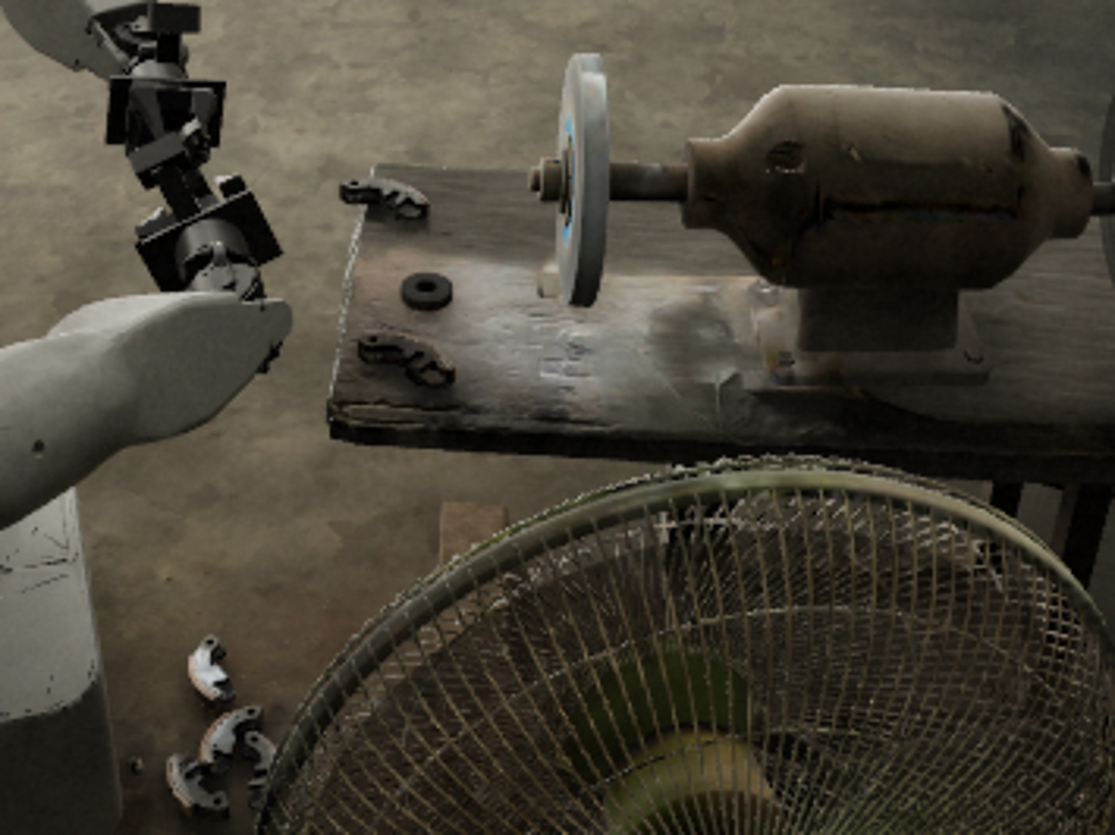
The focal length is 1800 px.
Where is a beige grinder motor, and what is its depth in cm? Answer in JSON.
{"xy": [865, 199], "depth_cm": 140.0}
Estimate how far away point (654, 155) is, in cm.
272.8
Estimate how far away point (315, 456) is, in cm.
213.9
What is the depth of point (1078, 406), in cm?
149.8
